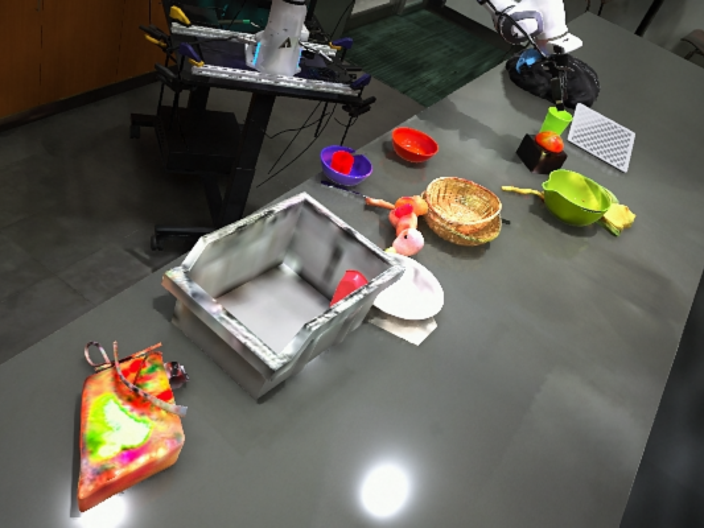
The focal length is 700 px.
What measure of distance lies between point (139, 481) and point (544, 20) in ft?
5.29

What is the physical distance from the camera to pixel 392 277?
131.7 centimetres

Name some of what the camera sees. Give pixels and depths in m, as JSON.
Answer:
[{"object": "brown wicker basket", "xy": [486, 235], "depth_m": 1.827}, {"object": "white rectangular panel", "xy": [602, 137], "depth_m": 2.466}, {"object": "red bowl", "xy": [414, 140], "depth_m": 2.076}, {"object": "colorful angular container", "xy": [132, 450], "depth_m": 0.992}, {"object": "gray bin", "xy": [256, 281], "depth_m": 1.440}, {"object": "green bowl", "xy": [567, 192], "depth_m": 2.109}]

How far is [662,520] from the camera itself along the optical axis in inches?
100.30

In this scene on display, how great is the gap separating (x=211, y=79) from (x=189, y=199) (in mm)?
983

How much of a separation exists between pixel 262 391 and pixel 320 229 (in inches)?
14.47

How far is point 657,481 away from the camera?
8.810ft

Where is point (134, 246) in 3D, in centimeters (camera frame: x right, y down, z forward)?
(-85.6, -7.0, 273.3)

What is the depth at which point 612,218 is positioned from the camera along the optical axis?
2.10 meters

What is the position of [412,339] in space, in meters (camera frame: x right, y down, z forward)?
(0.125, 0.157, 1.459)

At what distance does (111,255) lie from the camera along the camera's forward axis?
8.717ft

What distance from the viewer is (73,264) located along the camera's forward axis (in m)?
2.56

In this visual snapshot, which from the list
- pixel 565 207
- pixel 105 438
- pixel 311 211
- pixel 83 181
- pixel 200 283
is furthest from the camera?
pixel 83 181

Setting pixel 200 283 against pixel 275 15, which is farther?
pixel 275 15

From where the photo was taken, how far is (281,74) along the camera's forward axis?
2.26 m

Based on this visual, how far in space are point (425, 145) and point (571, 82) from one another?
927 mm

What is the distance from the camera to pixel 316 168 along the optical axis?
3.57 meters
